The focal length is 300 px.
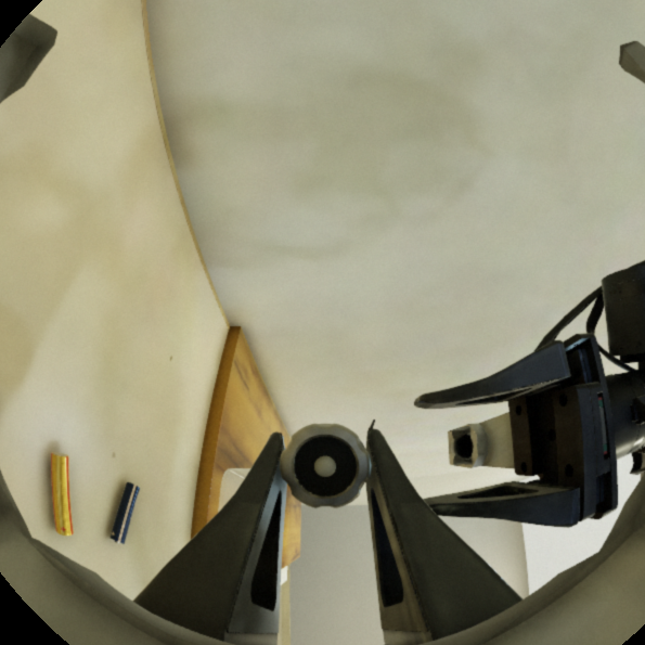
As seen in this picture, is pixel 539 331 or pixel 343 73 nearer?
pixel 343 73

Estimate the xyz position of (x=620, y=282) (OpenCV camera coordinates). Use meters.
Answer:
(0.199, -0.025, 0.127)

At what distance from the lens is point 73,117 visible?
95mm

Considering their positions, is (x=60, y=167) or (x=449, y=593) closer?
(x=449, y=593)

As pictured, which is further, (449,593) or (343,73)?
(343,73)

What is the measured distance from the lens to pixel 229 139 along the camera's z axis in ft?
0.66

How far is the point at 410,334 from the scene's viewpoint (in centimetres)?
38.9

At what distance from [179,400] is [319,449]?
0.21 metres

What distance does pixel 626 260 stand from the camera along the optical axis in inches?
9.96

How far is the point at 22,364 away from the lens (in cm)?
8.9

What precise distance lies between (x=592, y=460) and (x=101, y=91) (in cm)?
33.1

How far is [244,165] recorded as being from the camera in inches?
8.64

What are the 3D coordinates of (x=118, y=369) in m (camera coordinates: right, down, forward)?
(-0.136, 0.032, 0.167)

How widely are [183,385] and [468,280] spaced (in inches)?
12.58

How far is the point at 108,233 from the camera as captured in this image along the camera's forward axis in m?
0.15

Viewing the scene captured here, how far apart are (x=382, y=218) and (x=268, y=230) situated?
4.21 inches

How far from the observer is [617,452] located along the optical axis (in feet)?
0.31
